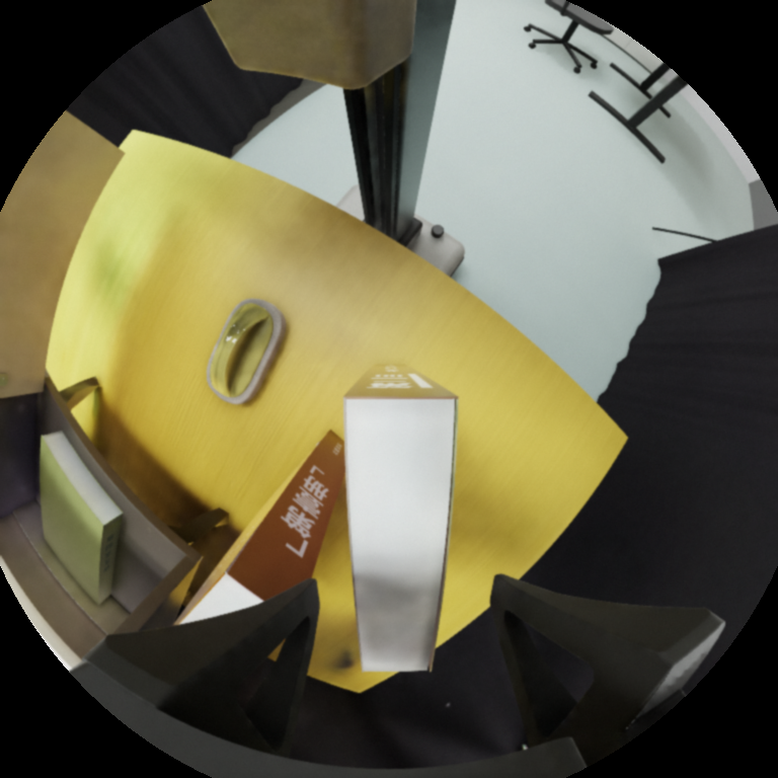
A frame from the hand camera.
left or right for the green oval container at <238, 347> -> left
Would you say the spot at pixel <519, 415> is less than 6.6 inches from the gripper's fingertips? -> no
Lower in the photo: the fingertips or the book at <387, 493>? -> the fingertips
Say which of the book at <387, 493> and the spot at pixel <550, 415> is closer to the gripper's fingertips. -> the book at <387, 493>
